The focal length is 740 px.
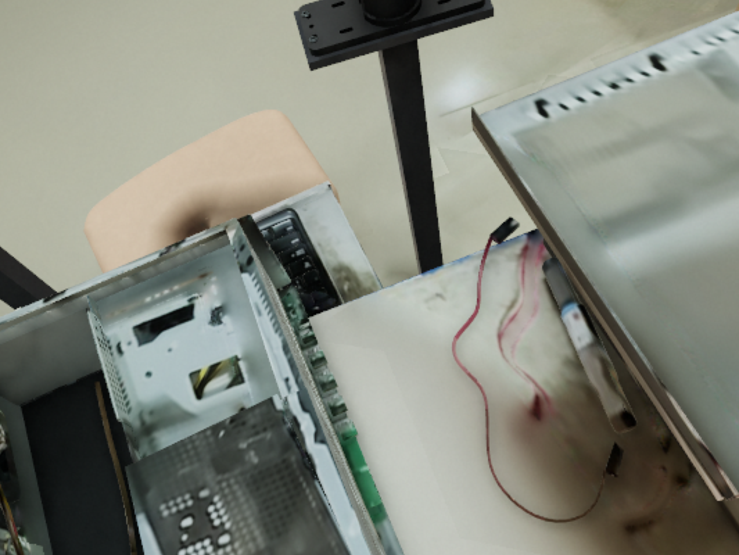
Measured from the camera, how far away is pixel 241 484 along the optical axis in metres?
0.493

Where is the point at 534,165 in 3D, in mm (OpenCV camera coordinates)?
(116, -78, 525)

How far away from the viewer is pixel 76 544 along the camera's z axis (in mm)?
631

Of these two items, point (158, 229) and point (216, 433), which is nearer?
point (216, 433)

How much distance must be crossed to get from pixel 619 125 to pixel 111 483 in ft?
1.681

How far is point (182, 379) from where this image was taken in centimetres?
56.4

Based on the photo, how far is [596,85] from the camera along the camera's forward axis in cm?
54.8

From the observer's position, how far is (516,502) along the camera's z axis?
594mm

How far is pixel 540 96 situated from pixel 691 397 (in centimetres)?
24.3

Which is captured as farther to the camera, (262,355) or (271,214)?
(271,214)

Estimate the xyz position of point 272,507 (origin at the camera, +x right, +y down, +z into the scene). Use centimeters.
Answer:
(-6.4, 15.1, 48.1)

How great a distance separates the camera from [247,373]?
0.559 metres

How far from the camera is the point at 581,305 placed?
25.40 inches

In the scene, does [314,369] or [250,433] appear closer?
[250,433]

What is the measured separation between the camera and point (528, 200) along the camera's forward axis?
1.654 feet

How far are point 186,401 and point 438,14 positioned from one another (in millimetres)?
501

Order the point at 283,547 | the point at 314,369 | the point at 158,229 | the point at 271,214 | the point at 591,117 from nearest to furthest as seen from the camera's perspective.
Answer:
1. the point at 283,547
2. the point at 591,117
3. the point at 314,369
4. the point at 271,214
5. the point at 158,229

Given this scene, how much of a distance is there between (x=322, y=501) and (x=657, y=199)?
0.301 m

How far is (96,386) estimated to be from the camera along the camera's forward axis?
2.240 ft

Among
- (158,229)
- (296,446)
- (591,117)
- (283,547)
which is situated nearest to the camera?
(283,547)

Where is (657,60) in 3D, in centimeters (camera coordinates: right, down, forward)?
(21.2, -15.9, 55.1)

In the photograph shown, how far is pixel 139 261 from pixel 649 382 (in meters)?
0.386

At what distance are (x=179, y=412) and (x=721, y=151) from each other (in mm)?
428
